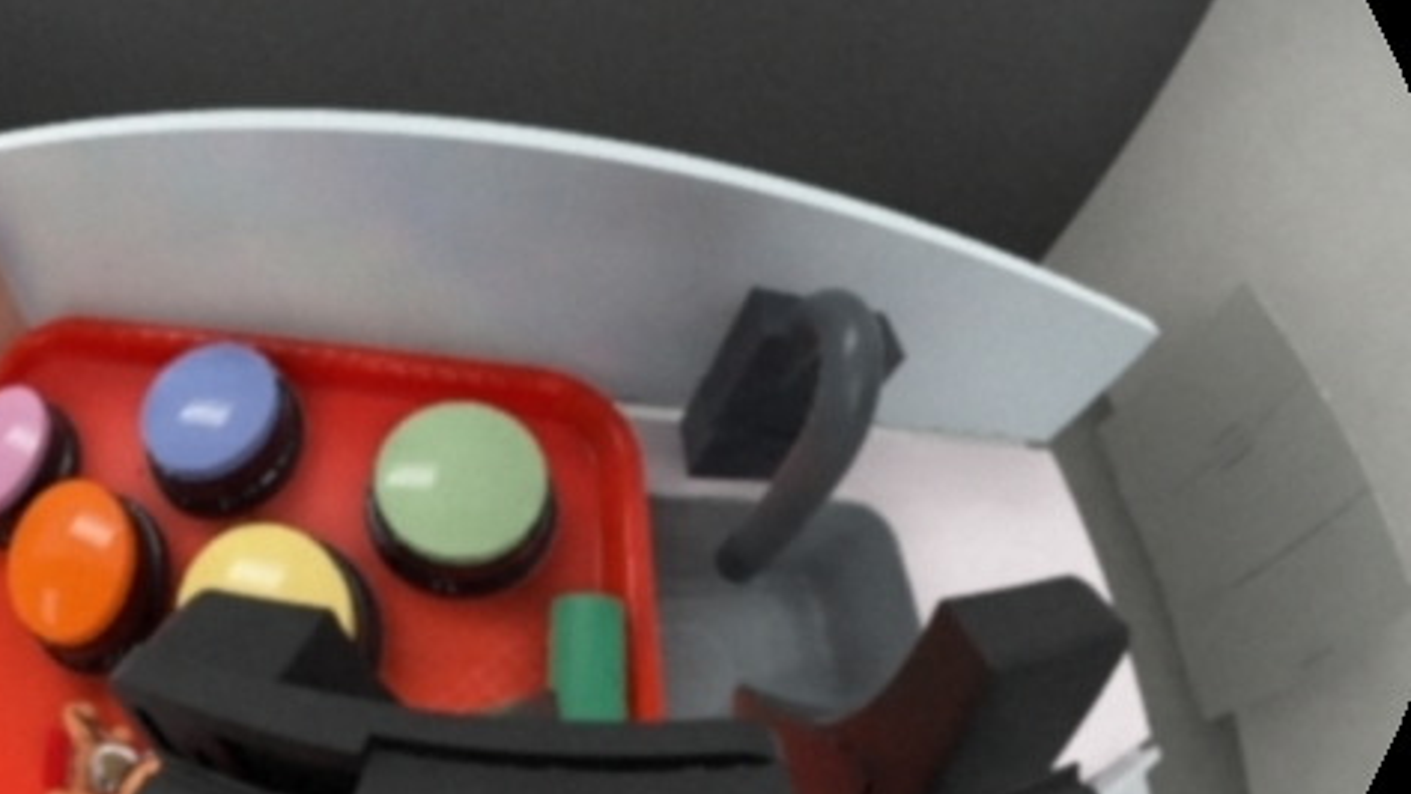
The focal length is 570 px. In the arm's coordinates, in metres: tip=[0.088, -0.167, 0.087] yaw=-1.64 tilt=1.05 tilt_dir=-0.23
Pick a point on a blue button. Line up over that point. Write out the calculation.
Blue button: at (228, 395)
Going straight down, the gripper lands at: (610, 719)
Error right in the picture ≈ -0.175 m
Error up in the picture ≈ 0.104 m
Picture right, in the arm's axes = (cos(yaw), sin(yaw)) = (cos(-1.64), sin(-1.64)) = (-0.069, -0.998)
Picture up, in the arm's axes = (-sin(yaw), cos(yaw)) = (0.998, -0.069)
Move = error right × picture right + error up × picture up = -0.175 × (-0.069, -0.998) + 0.104 × (0.998, -0.069) = (0.116, 0.167) m
Goal = tip + move = (0.088, -0.167) + (0.116, 0.167) = (0.204, 0.000) m
Length of the move = √(0.116² + 0.167²) = 0.203 m
Lined up already (within 0.02 m)? 0.203 ≥ 0.02, so no
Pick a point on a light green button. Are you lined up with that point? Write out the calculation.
Light green button: at (454, 538)
Going straight down, the gripper lands at: (610, 719)
Error right in the picture ≈ -0.061 m
Error up in the picture ≈ 0.061 m
Picture right, in the arm's axes = (cos(yaw), sin(yaw)) = (cos(-1.64), sin(-1.64)) = (-0.069, -0.998)
Picture up, in the arm's axes = (-sin(yaw), cos(yaw)) = (0.998, -0.069)
Move = error right × picture right + error up × picture up = -0.061 × (-0.069, -0.998) + 0.061 × (0.998, -0.069) = (0.065, 0.057) m
Goal = tip + move = (0.088, -0.167) + (0.065, 0.057) = (0.153, -0.110) m
Length of the move = √(0.065² + 0.057²) = 0.086 m
Lined up (within 0.02 m)? 0.086 ≥ 0.02, so no
